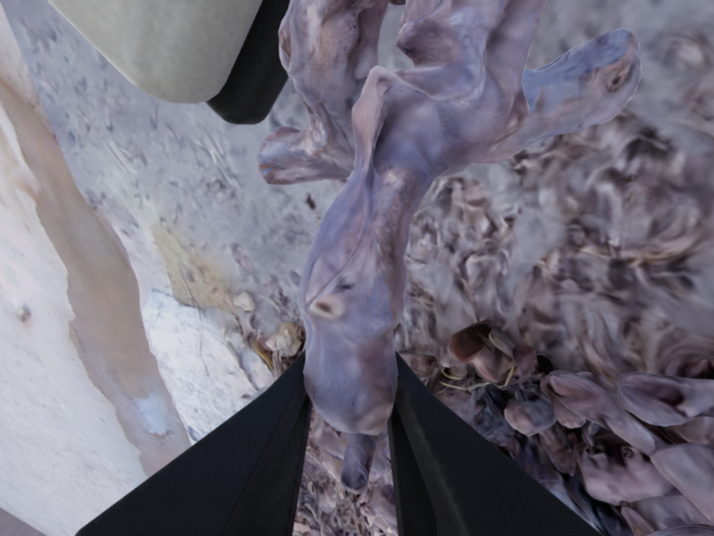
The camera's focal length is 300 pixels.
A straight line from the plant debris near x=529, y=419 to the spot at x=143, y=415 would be 121.6cm long.
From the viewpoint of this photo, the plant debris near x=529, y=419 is 34.1cm away.
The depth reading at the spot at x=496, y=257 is 35.6cm.
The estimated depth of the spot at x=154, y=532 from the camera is 3.9cm.
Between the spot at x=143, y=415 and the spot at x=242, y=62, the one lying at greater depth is the spot at x=143, y=415.
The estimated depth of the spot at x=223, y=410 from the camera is 71.0cm.
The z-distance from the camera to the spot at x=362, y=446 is 14.6cm.
